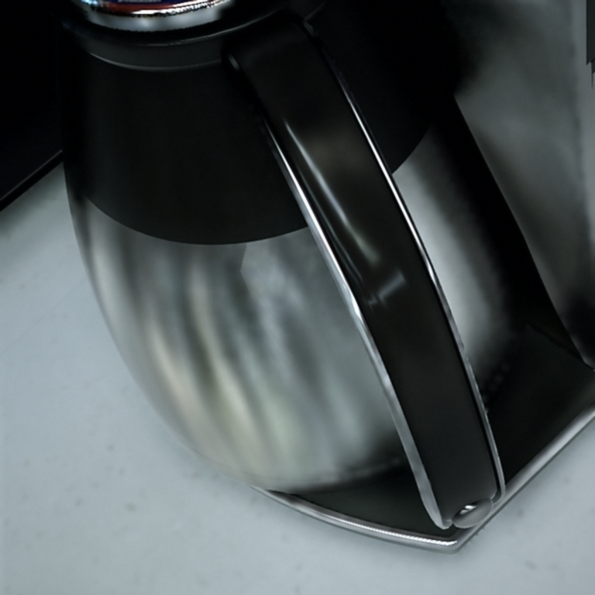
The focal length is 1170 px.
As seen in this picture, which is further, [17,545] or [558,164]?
[17,545]

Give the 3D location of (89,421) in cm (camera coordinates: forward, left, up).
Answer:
(46.5, 8.3, -5.0)

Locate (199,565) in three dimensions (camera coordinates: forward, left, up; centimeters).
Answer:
(42.1, 3.5, -9.7)

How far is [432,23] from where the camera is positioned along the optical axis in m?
0.289

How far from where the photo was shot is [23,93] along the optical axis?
482mm

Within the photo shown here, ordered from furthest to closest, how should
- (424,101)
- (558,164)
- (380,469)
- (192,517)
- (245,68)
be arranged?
1. (192,517)
2. (380,469)
3. (424,101)
4. (558,164)
5. (245,68)

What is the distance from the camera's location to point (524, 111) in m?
0.289

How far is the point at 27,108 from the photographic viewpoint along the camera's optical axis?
1.600 feet

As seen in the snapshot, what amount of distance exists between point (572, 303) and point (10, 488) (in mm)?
229

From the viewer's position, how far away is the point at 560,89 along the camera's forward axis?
0.271 m

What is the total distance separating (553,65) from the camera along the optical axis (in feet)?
0.870

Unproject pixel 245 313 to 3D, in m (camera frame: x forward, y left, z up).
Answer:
(0.332, 0.015, -0.005)

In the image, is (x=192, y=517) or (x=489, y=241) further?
(x=192, y=517)

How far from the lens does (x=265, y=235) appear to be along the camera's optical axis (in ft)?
1.028

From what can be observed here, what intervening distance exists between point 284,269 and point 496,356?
0.107 m

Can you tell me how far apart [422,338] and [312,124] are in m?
0.056

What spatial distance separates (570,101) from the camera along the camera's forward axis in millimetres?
272

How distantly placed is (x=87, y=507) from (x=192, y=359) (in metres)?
0.119

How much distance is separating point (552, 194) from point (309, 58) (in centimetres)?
8.6

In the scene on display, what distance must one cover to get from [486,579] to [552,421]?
60 mm

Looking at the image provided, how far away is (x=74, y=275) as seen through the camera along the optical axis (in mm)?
508

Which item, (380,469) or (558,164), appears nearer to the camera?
(558,164)

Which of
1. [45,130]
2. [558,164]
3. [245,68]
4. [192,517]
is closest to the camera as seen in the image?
[245,68]
